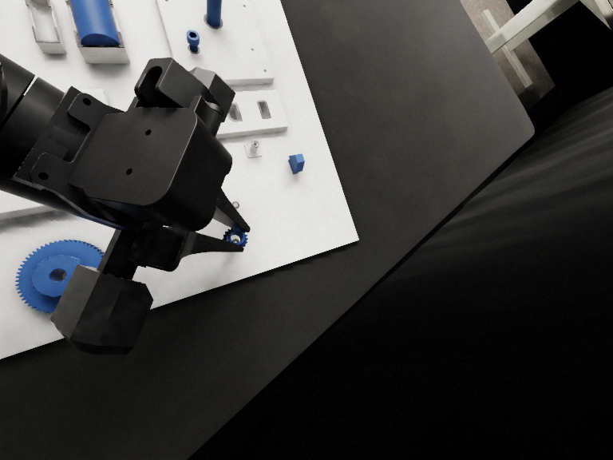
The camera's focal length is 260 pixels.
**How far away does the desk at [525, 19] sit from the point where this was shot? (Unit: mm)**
1107 mm

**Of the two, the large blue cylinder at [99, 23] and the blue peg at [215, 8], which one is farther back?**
the blue peg

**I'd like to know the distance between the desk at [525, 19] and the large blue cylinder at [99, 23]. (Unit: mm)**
1566 mm

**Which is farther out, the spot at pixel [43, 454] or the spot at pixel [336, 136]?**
the spot at pixel [336, 136]

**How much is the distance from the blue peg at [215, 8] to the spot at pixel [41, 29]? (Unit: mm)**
168 mm

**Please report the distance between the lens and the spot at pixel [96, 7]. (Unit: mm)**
250 mm

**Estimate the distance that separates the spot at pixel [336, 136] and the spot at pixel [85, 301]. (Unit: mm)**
326 mm

